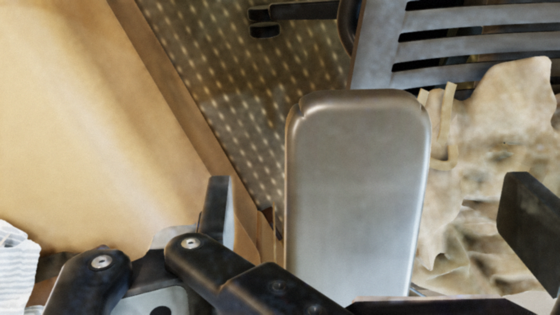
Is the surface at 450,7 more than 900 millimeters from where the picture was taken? no
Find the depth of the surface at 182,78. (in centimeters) Its depth is about 84.9 centimeters.
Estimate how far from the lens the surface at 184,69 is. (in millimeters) That's 843 millimeters.
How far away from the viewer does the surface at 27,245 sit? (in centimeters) The camera is 46.3 centimeters from the surface at 27,245.
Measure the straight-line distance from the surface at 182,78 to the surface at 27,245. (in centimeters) Straight line: 44.7 centimeters.
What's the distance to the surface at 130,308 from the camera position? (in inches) It's about 4.2 inches away.
